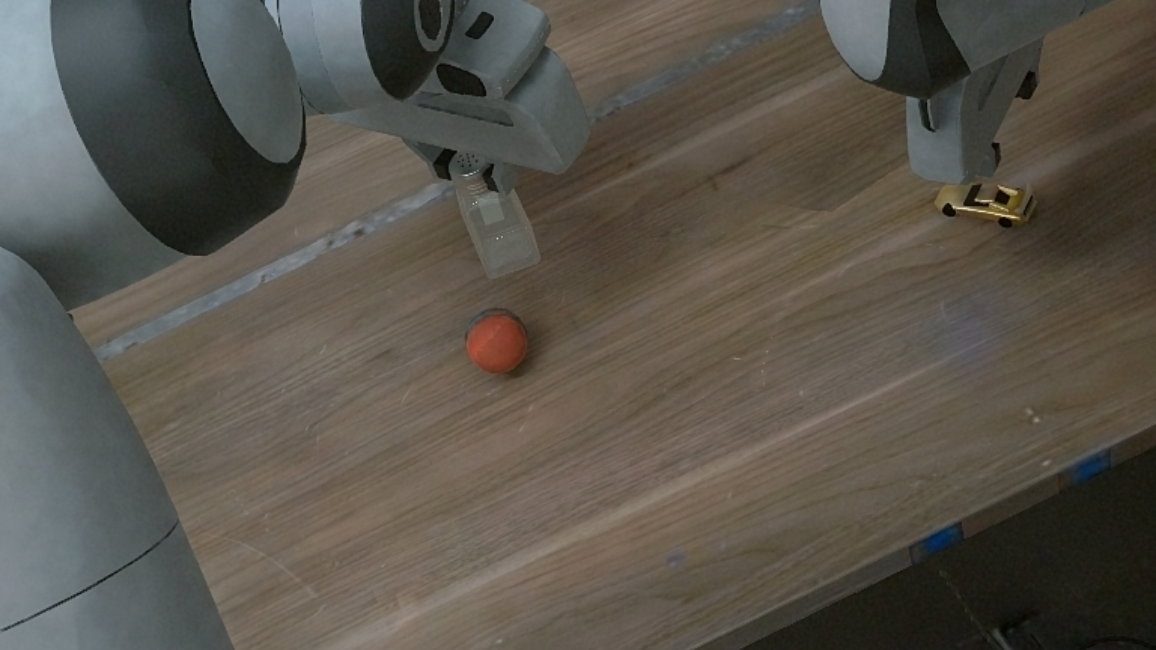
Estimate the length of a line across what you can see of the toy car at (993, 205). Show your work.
Actual size ≈ 6.7 cm
Edge pixels: (935, 205), (1035, 205)
Apparent size = 1035 - 935 = 100 px
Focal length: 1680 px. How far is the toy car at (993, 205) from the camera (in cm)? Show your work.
Depth = focal length × actual size / apparent size = 1680 × 6.7 / 100 = 112.6 cm
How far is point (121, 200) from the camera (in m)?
0.504
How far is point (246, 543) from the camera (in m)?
1.142
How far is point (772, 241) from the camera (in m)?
1.191
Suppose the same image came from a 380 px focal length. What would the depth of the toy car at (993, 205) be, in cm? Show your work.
Depth = focal length × actual size / apparent size = 380 × 6.7 / 100 = 25.5 cm
